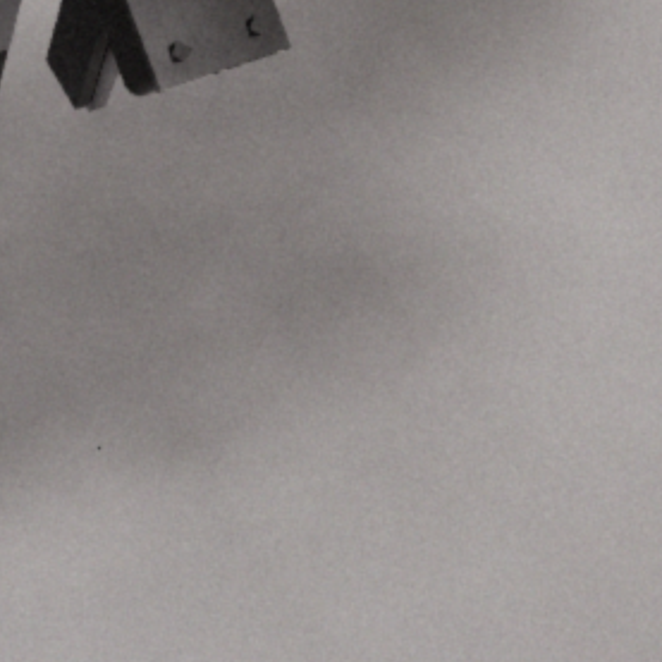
From where the picture was taken, the spot at pixel (440, 498) is about 57.7 cm away.
Between the spot at pixel (479, 632) and the spot at pixel (409, 96), the lens is nearest to the spot at pixel (479, 632).
From the viewpoint of this photo, the spot at pixel (197, 135) is 63.5 cm away.
The direct distance between the spot at pixel (440, 498) and the spot at pixel (431, 543) works out to 1.2 cm.
The camera sees the spot at pixel (515, 53) at a depth of 67.3 cm.
Measured in 3D, the distance from the spot at pixel (479, 632) to the spot at pixel (197, 135) is 14.7 cm.
The image puts the spot at pixel (644, 596) at a depth of 57.0 cm.
